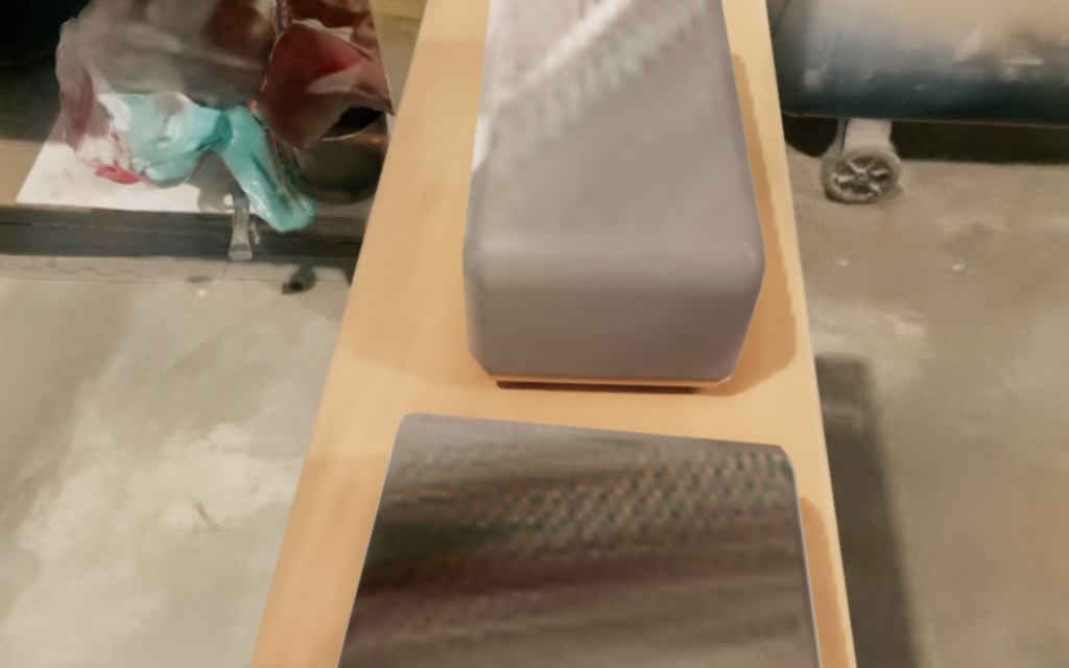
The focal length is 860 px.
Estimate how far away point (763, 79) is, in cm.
30.8
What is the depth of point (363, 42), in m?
1.233
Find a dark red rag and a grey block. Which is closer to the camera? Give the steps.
Dark red rag: at (321, 65), depth: about 107.2 cm
Grey block: at (656, 220), depth: about 19.6 cm
Depths: 19.6 < 107.2
Closer: grey block
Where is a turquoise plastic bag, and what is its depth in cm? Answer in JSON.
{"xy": [284, 211], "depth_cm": 106.4}
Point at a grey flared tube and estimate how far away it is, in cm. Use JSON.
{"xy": [241, 237], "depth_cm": 112.7}
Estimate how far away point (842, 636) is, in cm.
19.4
